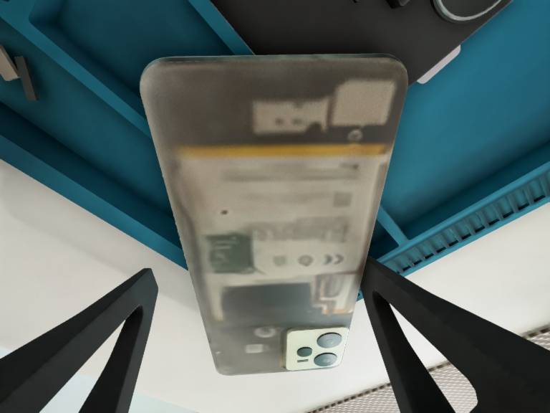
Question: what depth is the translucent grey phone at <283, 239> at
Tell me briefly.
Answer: Somewhere near 9.7cm.

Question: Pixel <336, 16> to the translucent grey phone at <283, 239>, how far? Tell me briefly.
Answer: Roughly 7.4cm.

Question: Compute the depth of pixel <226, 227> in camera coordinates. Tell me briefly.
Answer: Its depth is about 9.2cm.

